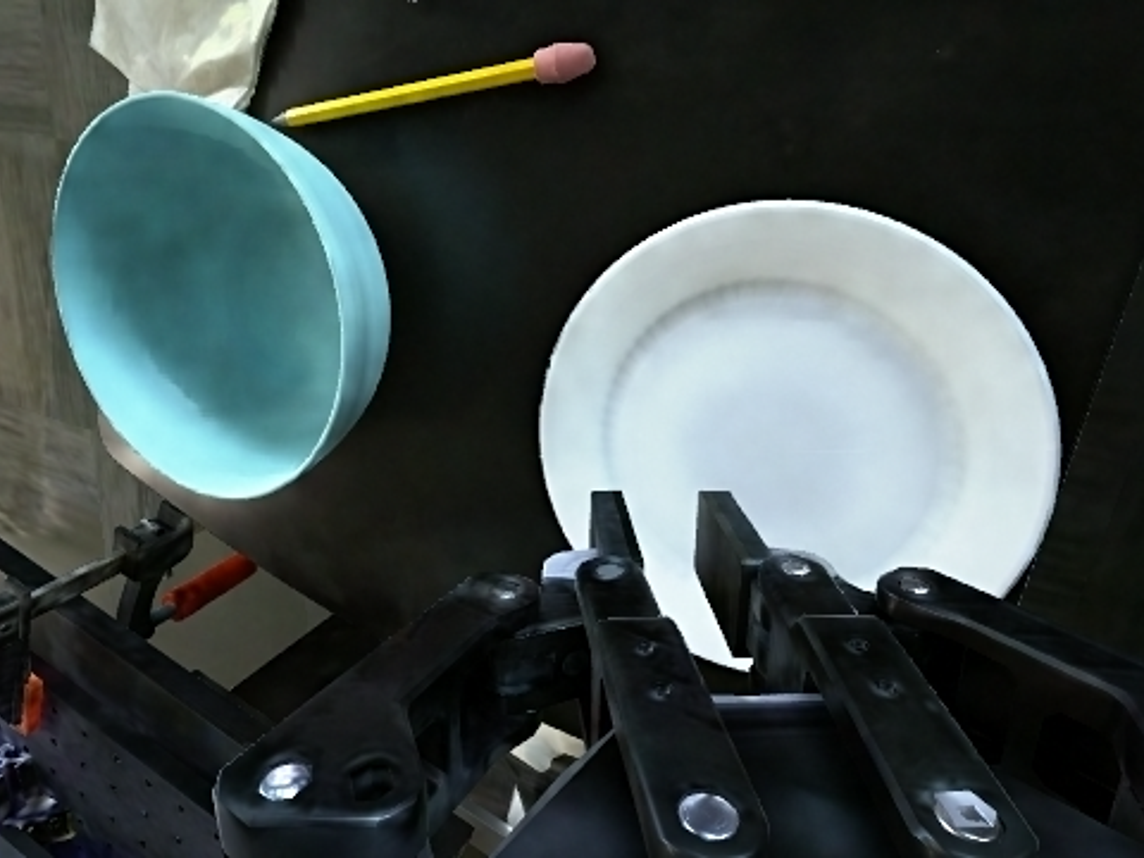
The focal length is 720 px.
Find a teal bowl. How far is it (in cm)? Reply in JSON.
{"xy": [291, 313], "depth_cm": 36.6}
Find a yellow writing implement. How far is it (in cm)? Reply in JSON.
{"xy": [577, 56], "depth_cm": 26.5}
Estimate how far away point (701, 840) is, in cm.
6.8
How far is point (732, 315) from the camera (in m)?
0.28
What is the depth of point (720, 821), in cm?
6.9
